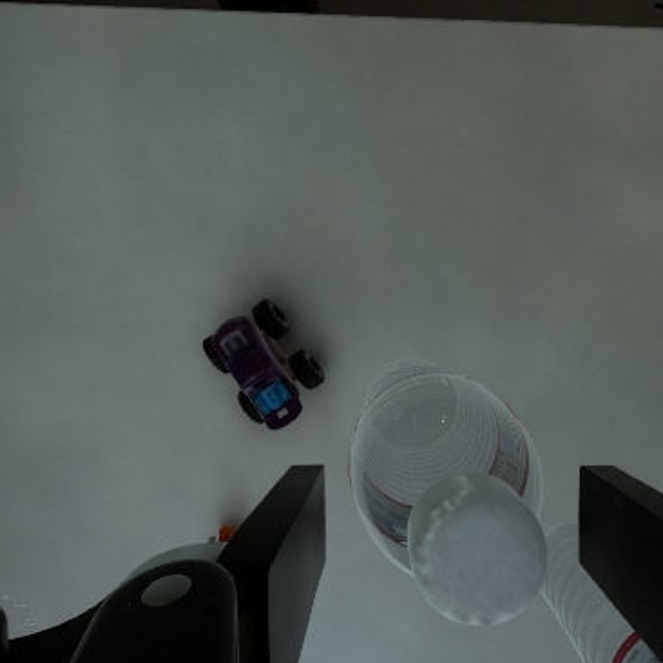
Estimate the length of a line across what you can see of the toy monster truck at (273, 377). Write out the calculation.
Real size ≈ 7.2 cm
Endpoints: (233, 317), (299, 414)
Apparent size = √((299 − 233)² + (414 − 317)²) = 117 px
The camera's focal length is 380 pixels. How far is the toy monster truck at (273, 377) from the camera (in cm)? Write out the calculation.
Distance from the camera = focal length × real size ÷ apparent size = 380 × 7.2 ÷ 117 = 23.4 cm
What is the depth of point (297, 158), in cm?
26.8
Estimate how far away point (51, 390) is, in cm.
27.0
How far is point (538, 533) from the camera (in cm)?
7.5
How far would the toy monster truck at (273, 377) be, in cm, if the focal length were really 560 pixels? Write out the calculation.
Distance from the camera = focal length × real size ÷ apparent size = 560 × 7.2 ÷ 117 = 34.5 cm
